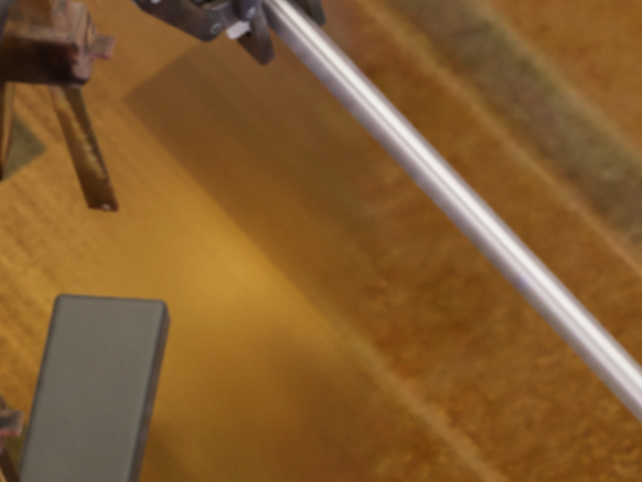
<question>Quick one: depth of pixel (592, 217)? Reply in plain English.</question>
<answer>Around 8.6 feet.</answer>
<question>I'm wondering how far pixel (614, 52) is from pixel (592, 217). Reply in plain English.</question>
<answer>I'd say 0.4 feet.</answer>
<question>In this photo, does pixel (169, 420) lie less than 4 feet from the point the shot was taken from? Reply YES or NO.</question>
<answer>NO</answer>
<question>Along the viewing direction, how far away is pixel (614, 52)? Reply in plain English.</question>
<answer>8.8 feet or so.</answer>
